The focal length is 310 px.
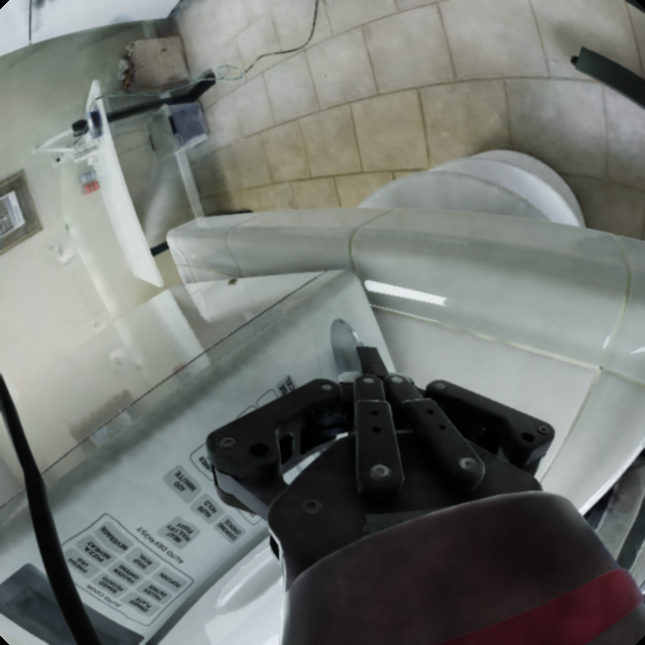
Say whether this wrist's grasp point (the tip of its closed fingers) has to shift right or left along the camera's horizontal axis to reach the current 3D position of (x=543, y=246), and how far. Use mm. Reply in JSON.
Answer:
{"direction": "right", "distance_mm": 80}

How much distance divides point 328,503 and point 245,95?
181.8 centimetres

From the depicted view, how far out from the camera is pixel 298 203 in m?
1.518

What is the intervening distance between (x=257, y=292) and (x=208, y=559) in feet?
0.542

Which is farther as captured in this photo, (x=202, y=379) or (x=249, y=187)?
(x=249, y=187)

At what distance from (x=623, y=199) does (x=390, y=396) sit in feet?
3.383

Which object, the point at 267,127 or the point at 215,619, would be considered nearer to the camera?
the point at 215,619

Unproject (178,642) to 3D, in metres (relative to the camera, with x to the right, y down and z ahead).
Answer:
(-0.076, 0.169, 0.087)

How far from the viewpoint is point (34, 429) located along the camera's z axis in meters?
0.134

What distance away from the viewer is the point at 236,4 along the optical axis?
0.951m

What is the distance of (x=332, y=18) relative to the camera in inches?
31.32

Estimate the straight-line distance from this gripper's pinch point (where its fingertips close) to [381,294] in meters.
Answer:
0.049

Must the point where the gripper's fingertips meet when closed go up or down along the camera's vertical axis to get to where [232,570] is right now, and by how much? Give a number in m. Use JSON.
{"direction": "down", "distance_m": 0.099}

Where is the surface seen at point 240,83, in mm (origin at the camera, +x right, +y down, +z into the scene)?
(-442, -1288, 1280)

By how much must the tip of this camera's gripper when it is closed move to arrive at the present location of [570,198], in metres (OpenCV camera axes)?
(0.684, -0.378, 0.459)

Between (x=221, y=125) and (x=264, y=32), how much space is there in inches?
27.15

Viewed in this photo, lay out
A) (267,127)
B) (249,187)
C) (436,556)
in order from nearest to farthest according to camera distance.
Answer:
1. (436,556)
2. (267,127)
3. (249,187)

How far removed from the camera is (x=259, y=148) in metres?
1.479

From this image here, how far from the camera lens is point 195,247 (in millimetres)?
354

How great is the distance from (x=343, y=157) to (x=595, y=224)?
39.38 inches

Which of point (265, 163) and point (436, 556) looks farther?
point (265, 163)

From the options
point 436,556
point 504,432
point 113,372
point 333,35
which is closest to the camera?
point 436,556

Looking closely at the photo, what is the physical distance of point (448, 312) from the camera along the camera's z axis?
167 millimetres

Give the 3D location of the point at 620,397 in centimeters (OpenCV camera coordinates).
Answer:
(15.6, 3.9, 10.6)

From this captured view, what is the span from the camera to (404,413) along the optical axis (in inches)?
4.11

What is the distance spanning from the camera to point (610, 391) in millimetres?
110

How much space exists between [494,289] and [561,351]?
50 millimetres
